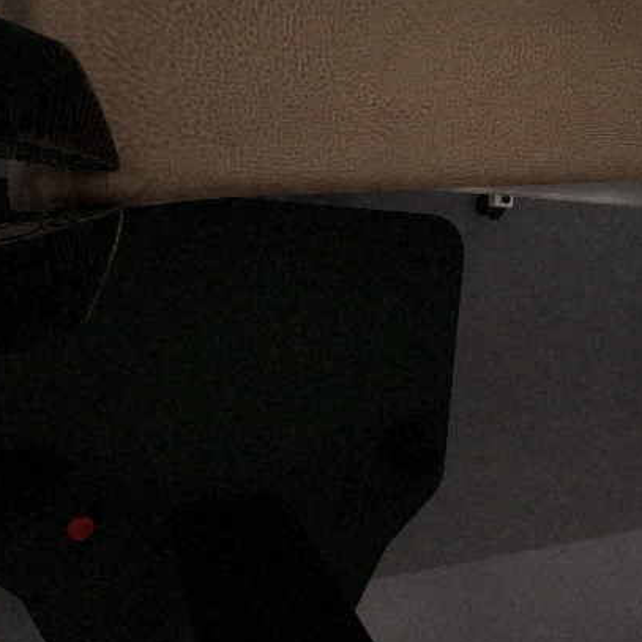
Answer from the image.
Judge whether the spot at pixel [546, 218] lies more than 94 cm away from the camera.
Yes
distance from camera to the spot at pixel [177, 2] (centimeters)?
Approximately 19.9 cm.
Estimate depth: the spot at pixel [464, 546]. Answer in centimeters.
About 132.1 cm.
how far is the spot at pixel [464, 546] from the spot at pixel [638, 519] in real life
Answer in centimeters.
Close to 49.5 cm.
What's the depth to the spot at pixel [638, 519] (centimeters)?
Roughly 149.7 cm from the viewpoint.
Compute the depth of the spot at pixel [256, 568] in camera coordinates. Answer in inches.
It's roughly 25.1 in from the lens.
